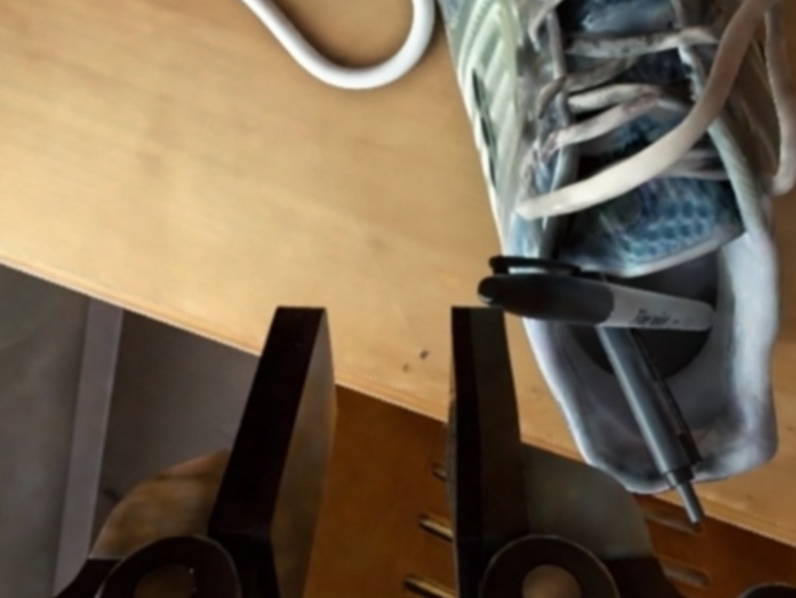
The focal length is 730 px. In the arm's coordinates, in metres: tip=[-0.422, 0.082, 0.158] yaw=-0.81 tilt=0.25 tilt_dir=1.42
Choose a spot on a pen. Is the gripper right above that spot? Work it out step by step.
Pen: pixel (678, 452)
Where the gripper would land: (481, 128)
Offset right in the picture ~ 0.062 m
Offset up in the picture ~ -0.080 m
Picture right, in the arm's axes = (cos(yaw), sin(yaw)) = (cos(-0.81), sin(-0.81)) = (0.689, -0.724)
Picture up, in the arm's axes = (-sin(yaw), cos(yaw)) = (0.724, 0.689)
Move = offset right * picture right + offset up * picture up = 0.062 * (0.689, -0.724) + (-0.080) * (0.724, 0.689) = (-0.015, -0.100) m
Goal = tip + move = (-0.422, 0.082) + (-0.015, -0.100) = (-0.437, -0.018) m
Length of the move = sqrt((-0.015)**2 + (-0.100)**2) = 0.101 m
Lined up (within 0.02 m)? 0.101 >= 0.02, so no
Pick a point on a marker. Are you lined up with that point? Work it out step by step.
Marker: pixel (675, 310)
Where the gripper would land: (481, 128)
Offset right in the picture ~ 0.064 m
Offset up in the picture ~ -0.055 m
Picture right, in the arm's axes = (cos(yaw), sin(yaw)) = (cos(-0.81), sin(-0.81)) = (0.689, -0.724)
Picture up, in the arm's axes = (-sin(yaw), cos(yaw)) = (0.724, 0.689)
Move = offset right * picture right + offset up * picture up = 0.064 * (0.689, -0.724) + (-0.055) * (0.724, 0.689) = (0.004, -0.084) m
Goal = tip + move = (-0.422, 0.082) + (0.004, -0.084) = (-0.418, -0.002) m
Length of the move = sqrt(0.004**2 + (-0.084)**2) = 0.084 m
Lined up (within 0.02 m)? 0.084 >= 0.02, so no
